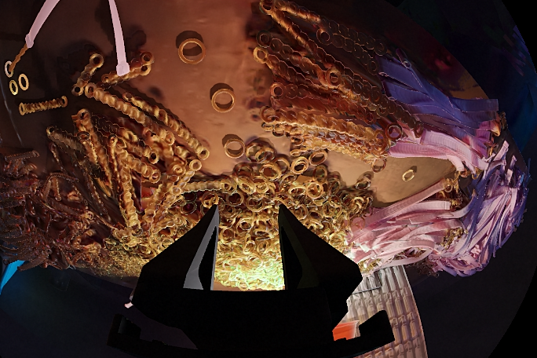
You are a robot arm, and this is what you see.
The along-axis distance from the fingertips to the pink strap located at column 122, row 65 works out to 9.8 cm.
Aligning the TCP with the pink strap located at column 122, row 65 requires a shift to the left.
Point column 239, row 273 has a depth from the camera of 37.3 cm.
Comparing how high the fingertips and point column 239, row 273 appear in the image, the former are higher.
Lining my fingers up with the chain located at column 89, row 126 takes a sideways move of 20.1 cm left.
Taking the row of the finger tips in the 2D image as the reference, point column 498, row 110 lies above it.
